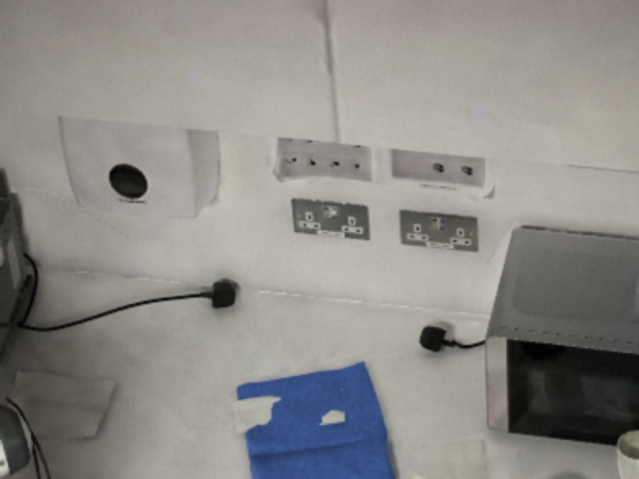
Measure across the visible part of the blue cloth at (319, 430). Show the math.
Actual size ≈ 25.1 cm
Edges: (247, 443), (383, 419)
Apparent size = √((383 − 247)² + (443 − 419)²) = 138 px
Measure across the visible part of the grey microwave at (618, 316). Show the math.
Actual size ≈ 36.7 cm
Edges: (604, 444), (628, 240)
Apparent size = √((628 − 604)² + (444 − 240)²) = 205 px
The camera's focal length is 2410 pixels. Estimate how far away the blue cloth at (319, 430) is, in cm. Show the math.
Distance = focal length × actual size / apparent size = 2410 × 25.1 / 138 = 438.3 cm
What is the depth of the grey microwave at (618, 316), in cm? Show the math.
Distance = focal length × actual size / apparent size = 2410 × 36.7 / 205 = 431.4 cm
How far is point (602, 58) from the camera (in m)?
3.734
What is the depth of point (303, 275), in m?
4.584
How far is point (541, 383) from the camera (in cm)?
420.6
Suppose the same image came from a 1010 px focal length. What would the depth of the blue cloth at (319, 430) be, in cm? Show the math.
Distance = focal length × actual size / apparent size = 1010 × 25.1 / 138 = 183.7 cm
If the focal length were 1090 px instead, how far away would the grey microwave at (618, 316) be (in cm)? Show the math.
Distance = focal length × actual size / apparent size = 1090 × 36.7 / 205 = 195.1 cm
